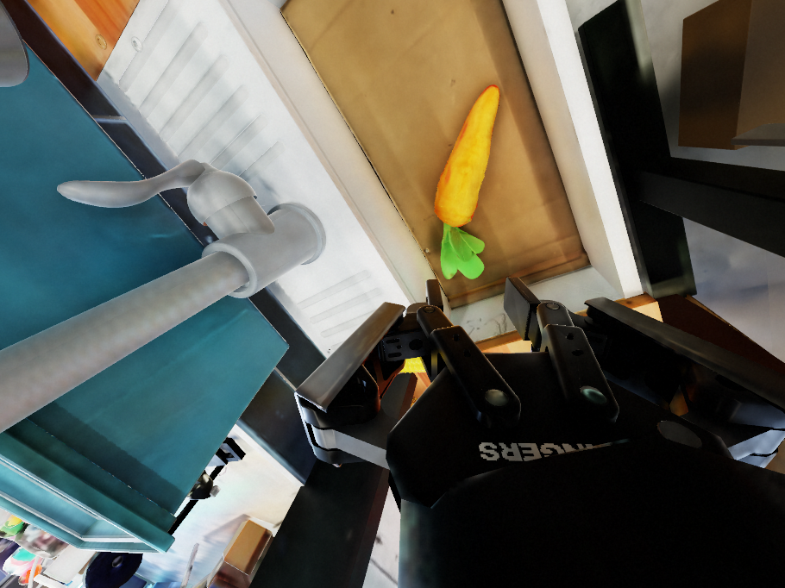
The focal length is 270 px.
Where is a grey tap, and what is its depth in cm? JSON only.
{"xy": [0, 406], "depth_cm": 7.2}
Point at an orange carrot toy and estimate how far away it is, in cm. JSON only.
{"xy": [464, 183], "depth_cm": 22.4}
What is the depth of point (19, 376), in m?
0.07
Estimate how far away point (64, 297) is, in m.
0.12
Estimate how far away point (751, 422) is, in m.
0.07
